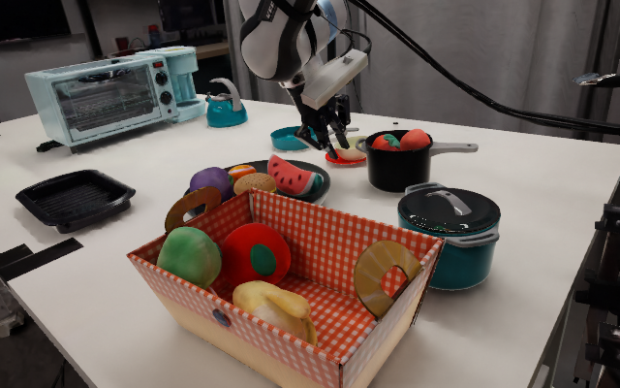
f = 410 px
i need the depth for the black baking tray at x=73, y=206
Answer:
The z-distance from the camera to the black baking tray at x=73, y=206 is 77.7 centimetres.
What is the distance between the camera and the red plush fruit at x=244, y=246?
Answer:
From where the picture was taken, the red plush fruit at x=244, y=246 is about 45.0 centimetres away.
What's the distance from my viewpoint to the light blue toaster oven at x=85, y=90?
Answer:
From the lens, the light blue toaster oven at x=85, y=90 is about 105.0 centimetres away.
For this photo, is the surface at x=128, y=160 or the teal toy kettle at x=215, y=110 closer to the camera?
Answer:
Weighing the surface at x=128, y=160 against the teal toy kettle at x=215, y=110 for camera distance, the nearer is the surface at x=128, y=160.
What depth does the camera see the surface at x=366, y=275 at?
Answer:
The depth of the surface at x=366, y=275 is 32.2 centimetres.
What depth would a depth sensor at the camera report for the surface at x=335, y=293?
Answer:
From the look of it, the surface at x=335, y=293 is 47.5 centimetres from the camera.
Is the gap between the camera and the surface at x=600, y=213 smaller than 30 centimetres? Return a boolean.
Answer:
false
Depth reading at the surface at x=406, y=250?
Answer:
Along the camera's viewing axis, the surface at x=406, y=250 is 35.9 centimetres out.
